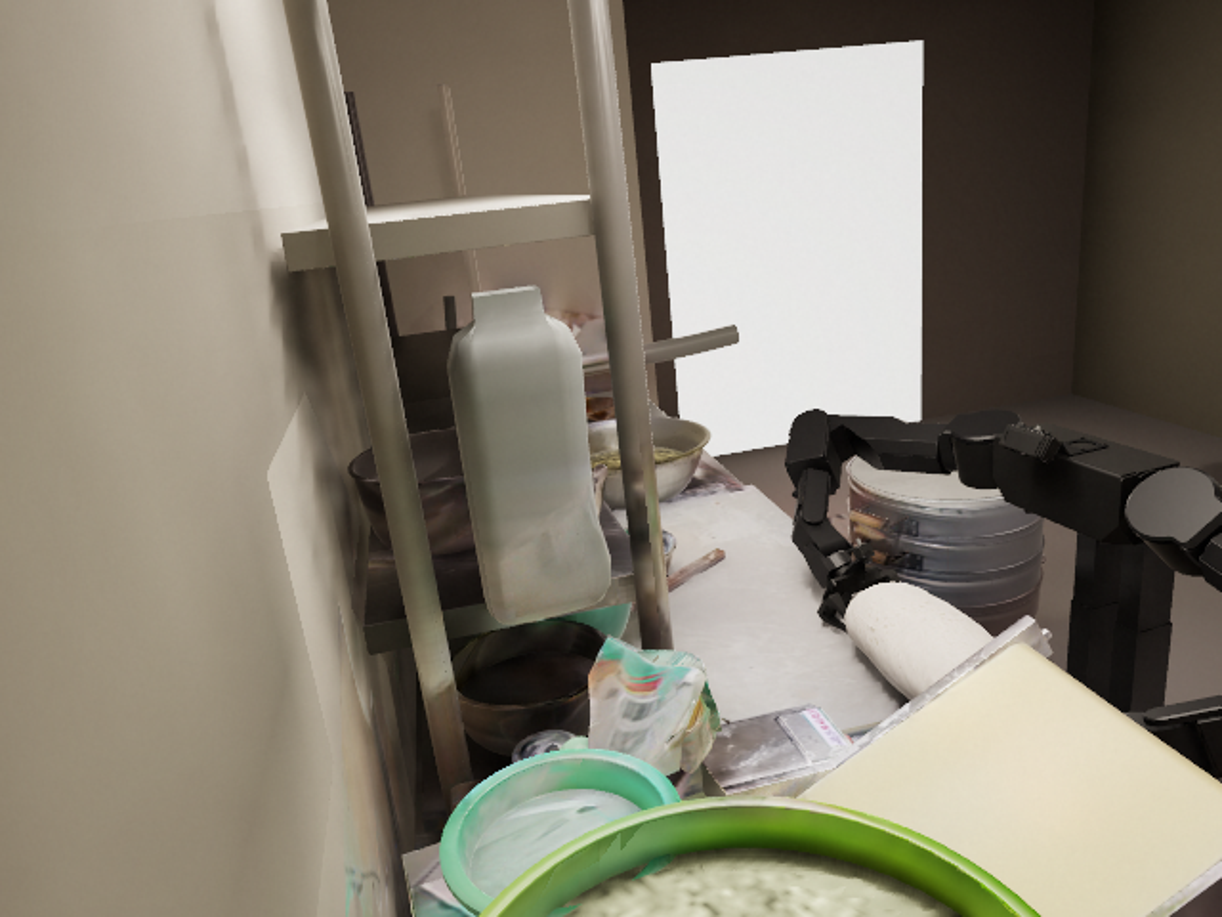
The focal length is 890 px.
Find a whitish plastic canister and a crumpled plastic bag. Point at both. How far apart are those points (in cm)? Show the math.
Whitish plastic canister: at (501, 438), depth ≈ 95.9 cm
Crumpled plastic bag: at (629, 694), depth ≈ 94.9 cm
Offset in the image plane ≈ 30.7 cm
Depth offset = 95.9 − 94.9 = 1.0 cm
Distance = √(offset in the image plane² + depth offset²) = √(30.7² + 1.0²) = 30.7 cm
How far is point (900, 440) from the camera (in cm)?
169.0
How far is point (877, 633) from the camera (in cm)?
135.9
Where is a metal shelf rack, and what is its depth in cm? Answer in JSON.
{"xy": [417, 591], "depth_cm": 104.7}
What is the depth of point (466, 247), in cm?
97.1
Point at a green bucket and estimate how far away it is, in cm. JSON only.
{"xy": [571, 772], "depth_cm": 86.3}
